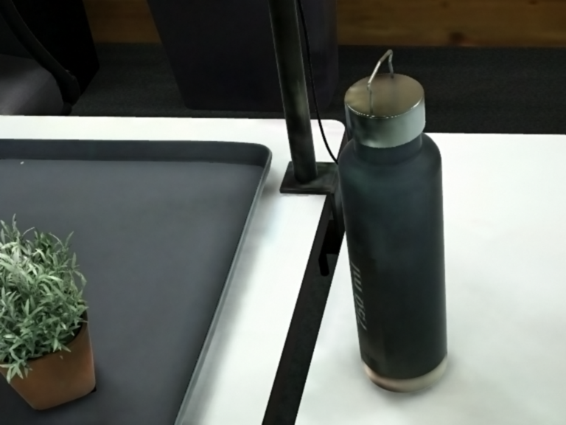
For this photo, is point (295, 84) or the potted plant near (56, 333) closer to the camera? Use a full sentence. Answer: Weighing point (295, 84) against the potted plant near (56, 333) for camera distance, the nearer is the potted plant near (56, 333).
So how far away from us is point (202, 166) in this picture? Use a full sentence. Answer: Point (202, 166) is at a depth of 100.6 cm.
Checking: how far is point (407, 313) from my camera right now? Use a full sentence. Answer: In camera coordinates, point (407, 313) has a depth of 68.7 cm.
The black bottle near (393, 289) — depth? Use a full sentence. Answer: The camera is separated from the black bottle near (393, 289) by 67.1 cm.
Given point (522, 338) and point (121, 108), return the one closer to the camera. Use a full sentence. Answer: Weighing point (522, 338) against point (121, 108) for camera distance, the nearer is point (522, 338).
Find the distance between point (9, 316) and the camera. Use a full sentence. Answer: The camera sees point (9, 316) at a depth of 71.7 cm.
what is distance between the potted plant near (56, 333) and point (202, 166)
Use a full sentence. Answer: The distance from the potted plant near (56, 333) to point (202, 166) is 34.5 cm.
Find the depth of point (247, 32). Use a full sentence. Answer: Point (247, 32) sits 226.9 cm from the camera.
